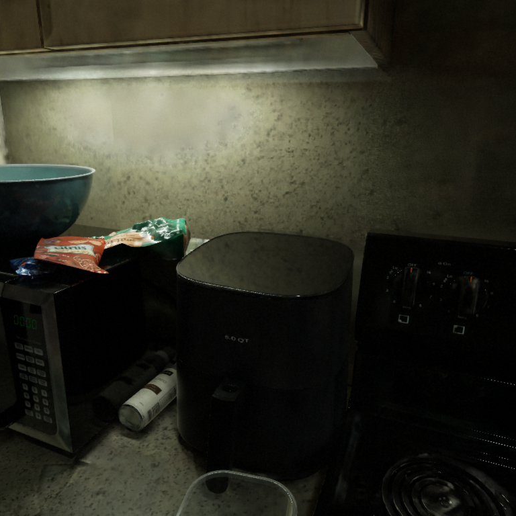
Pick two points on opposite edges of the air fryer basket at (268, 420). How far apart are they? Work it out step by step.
True size ≈ 23.8 cm
Opposite edges: (177, 412), (333, 419)
Size in pixels = √((333 − 177)² + (419 − 412)²) = 156 px
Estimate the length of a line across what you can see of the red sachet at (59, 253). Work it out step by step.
True size ≈ 10.1 cm
Opposite edges: (34, 252), (101, 255)
Size in pixels = √((101 − 34)² + (255 − 252)²) = 67 px
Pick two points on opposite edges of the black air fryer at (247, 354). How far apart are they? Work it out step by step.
True size ≈ 25.7 cm
Opposite edges: (176, 351), (348, 360)
Size in pixels = √((348 − 176)² + (360 − 351)²) = 172 px
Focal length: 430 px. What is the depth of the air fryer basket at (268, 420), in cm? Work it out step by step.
Distance = focal length × true size / size in pixels = 430 × 23.8 / 156 = 65.6 cm
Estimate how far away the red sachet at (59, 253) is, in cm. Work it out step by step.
Distance = focal length × true size / size in pixels = 430 × 10.1 / 67 = 64.8 cm
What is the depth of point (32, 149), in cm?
100.7
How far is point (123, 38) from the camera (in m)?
0.518
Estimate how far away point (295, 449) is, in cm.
60.6
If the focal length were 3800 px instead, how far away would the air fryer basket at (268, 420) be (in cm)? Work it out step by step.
Distance = focal length × true size / size in pixels = 3800 × 23.8 / 156 = 579.7 cm
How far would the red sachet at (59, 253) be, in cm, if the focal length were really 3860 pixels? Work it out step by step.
Distance = focal length × true size / size in pixels = 3860 × 10.1 / 67 = 581.9 cm
